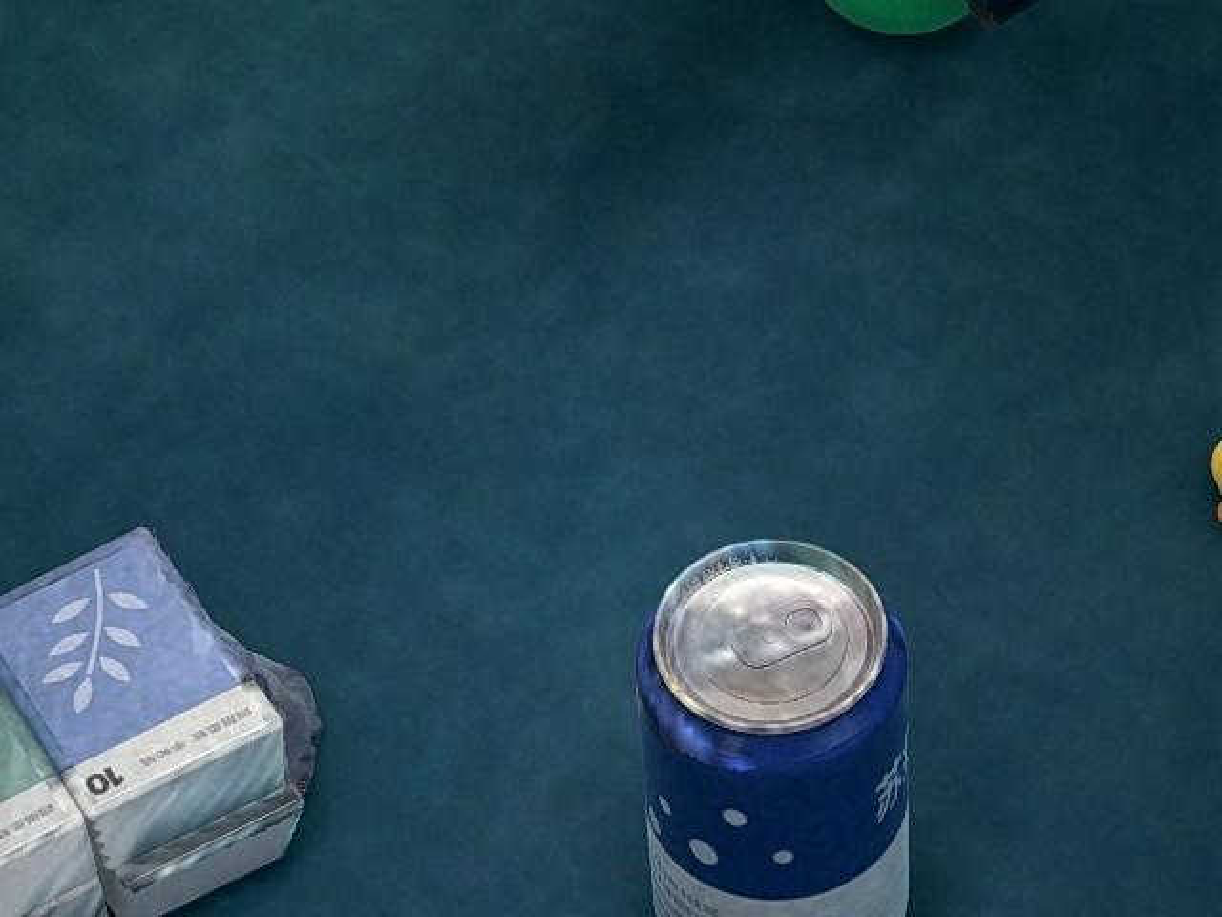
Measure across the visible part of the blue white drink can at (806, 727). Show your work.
True span ~ 6.2 cm
Edges: (640, 727), (908, 727)
Span in pixels = 908 - 640 = 268 px
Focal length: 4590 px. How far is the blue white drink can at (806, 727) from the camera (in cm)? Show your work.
Distance from the camera = focal length * true span / span in pixels = 4590 * 6.2 / 268 = 106.2 cm
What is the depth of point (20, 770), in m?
1.13
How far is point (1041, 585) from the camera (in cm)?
121.1
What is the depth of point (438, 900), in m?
1.16
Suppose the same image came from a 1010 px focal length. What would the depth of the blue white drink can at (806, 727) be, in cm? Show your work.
Distance from the camera = focal length * true span / span in pixels = 1010 * 6.2 / 268 = 23.4 cm
